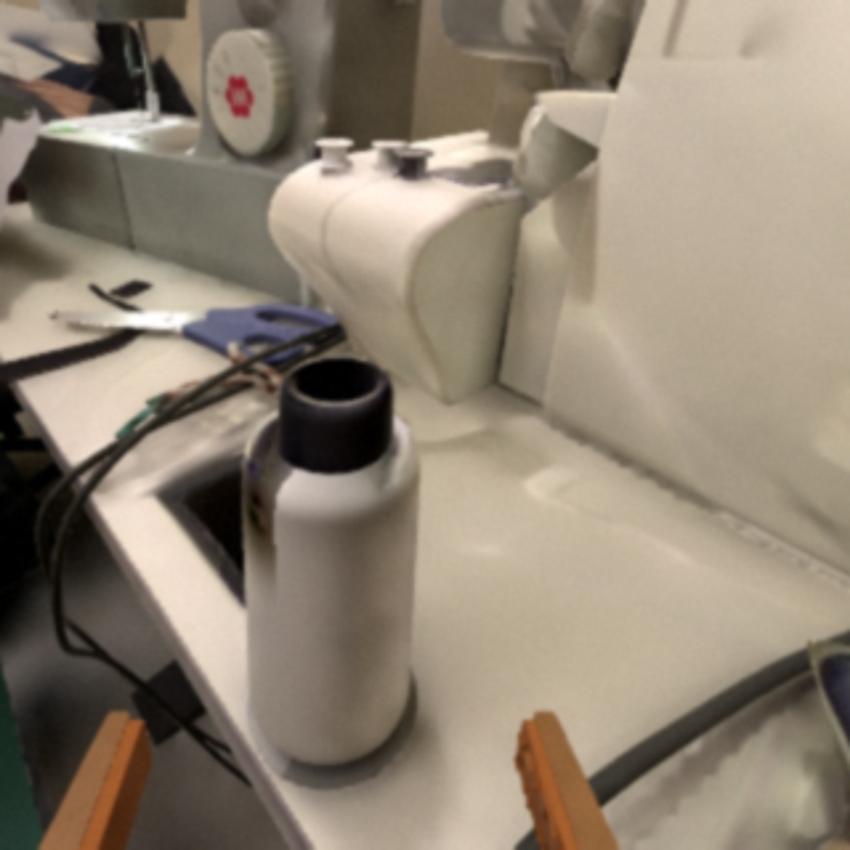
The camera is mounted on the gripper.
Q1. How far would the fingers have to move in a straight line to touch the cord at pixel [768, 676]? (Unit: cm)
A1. 15.5 cm

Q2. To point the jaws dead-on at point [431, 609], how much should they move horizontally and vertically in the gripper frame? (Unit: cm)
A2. right by 3.6 cm; down by 5.3 cm

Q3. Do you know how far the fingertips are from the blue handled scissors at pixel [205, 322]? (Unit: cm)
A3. 33.9 cm

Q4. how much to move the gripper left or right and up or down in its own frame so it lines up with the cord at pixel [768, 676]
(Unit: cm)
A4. right by 13.7 cm; down by 4.5 cm

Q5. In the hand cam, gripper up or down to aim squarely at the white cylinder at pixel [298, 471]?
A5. up

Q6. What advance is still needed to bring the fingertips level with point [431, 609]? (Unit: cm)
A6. 9.5 cm

